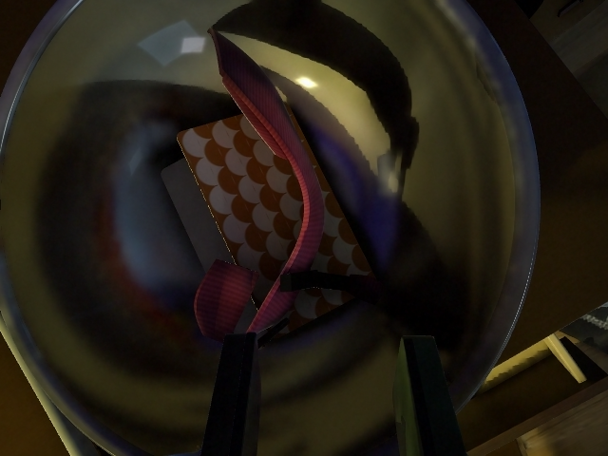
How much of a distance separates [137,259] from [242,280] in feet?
0.255

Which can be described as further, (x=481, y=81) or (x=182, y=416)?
(x=182, y=416)

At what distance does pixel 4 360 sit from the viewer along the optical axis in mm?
278

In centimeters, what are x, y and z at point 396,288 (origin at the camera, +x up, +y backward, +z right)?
(-2.5, -20.9, 3.9)

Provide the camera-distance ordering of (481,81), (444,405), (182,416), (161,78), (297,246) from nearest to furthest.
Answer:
(444,405) < (481,81) < (297,246) < (182,416) < (161,78)

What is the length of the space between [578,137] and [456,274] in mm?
81

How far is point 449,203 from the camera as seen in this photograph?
0.630ft

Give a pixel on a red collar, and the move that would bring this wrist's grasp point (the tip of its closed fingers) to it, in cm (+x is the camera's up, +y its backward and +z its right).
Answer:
[260,96], offset (7.7, -6.8, -2.1)

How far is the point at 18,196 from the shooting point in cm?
19.5

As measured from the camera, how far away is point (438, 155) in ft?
0.637

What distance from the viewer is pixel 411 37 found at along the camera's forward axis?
0.175m

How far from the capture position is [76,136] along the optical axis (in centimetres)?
21.0

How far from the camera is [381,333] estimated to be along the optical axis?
20.4cm

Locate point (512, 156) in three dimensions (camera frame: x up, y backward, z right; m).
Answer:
(0.020, -0.142, 0.059)

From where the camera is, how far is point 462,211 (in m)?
0.185

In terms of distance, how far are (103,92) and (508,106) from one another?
0.522ft

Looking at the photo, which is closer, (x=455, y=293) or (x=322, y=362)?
(x=455, y=293)

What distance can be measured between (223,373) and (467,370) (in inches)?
3.17
